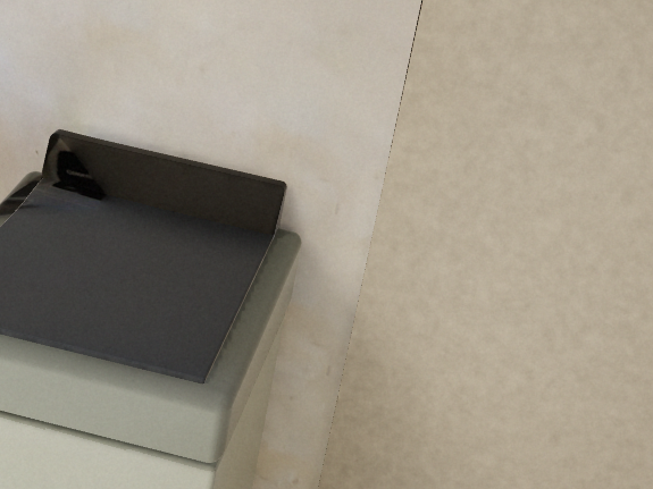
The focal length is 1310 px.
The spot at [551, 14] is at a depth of 2.33 m.
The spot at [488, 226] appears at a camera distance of 2.51 m.
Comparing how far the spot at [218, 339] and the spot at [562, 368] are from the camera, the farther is the spot at [562, 368].
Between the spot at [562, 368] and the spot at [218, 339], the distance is 0.74 m.
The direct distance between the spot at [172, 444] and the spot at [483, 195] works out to 0.79 m.
